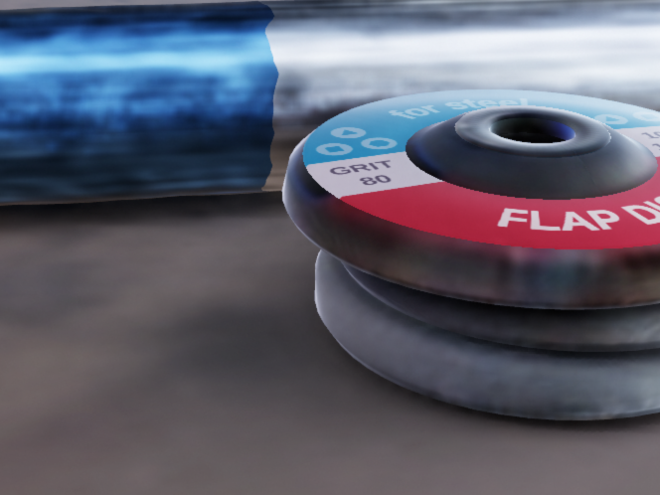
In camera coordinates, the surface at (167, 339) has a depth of 0.28 m.
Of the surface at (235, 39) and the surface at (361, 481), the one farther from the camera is the surface at (235, 39).
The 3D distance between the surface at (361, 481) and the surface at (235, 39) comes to 0.12 m.
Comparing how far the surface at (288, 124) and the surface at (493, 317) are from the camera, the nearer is the surface at (493, 317).
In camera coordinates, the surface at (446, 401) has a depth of 0.25 m.
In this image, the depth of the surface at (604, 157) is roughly 0.26 m.
